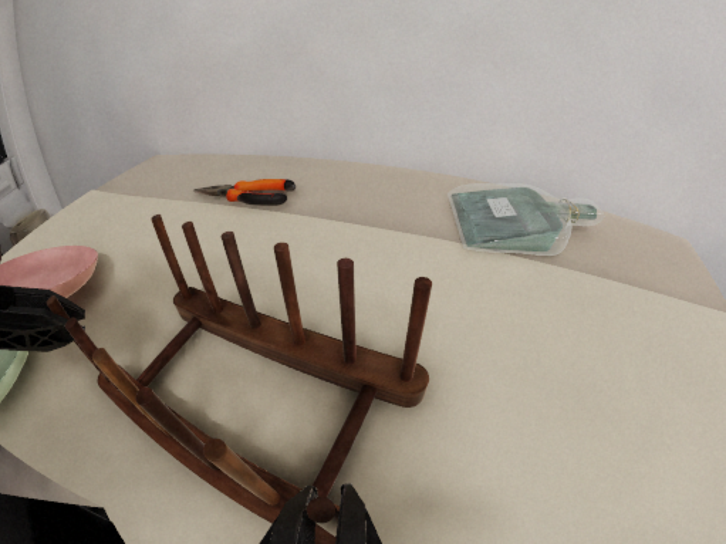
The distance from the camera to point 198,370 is twenty-one centimetres.
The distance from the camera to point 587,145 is thirty-nine centimetres.
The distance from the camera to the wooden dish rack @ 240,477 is nine centimetres.
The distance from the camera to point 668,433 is fifteen centimetres.
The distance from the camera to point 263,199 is thirty-nine centimetres.
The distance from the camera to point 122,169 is seventy-seven centimetres.
